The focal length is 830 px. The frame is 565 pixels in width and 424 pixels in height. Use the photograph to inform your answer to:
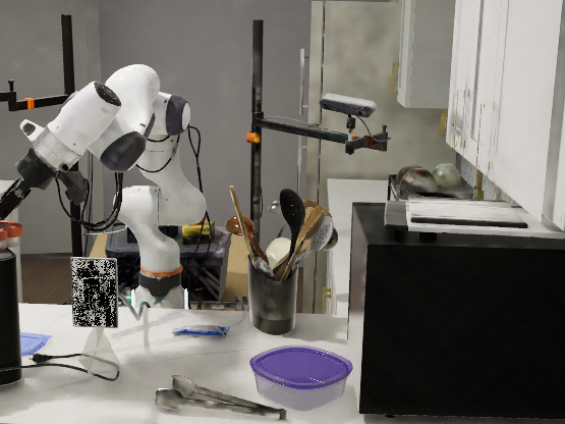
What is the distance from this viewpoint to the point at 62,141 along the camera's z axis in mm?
1587

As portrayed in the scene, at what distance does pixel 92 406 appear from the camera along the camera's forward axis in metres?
1.505

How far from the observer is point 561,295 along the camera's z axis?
4.615 ft

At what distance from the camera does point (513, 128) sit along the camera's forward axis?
1.611m

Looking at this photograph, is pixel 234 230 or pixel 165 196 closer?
pixel 234 230

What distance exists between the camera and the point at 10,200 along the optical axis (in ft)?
5.164

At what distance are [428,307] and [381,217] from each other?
0.826ft

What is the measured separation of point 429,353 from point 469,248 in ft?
0.651

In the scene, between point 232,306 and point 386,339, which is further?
point 232,306

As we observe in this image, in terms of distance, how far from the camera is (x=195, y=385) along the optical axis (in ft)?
5.058

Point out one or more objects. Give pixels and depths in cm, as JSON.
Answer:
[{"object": "purple container lid", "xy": [300, 362], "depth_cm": 158.0}, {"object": "orange cookie cutter", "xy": [0, 232], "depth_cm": 156.3}, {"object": "flat rectangular slab", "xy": [481, 208], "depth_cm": 158.2}]

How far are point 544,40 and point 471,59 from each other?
2.101 feet

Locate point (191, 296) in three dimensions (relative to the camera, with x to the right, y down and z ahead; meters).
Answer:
(-0.281, 0.261, 2.563)

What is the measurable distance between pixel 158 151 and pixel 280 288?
571 millimetres

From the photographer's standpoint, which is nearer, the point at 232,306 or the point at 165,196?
the point at 165,196

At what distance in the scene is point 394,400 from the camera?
1.453 m

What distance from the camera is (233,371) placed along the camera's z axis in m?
1.674

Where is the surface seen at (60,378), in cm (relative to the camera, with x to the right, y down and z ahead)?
(-43.6, 32.7, 162.1)
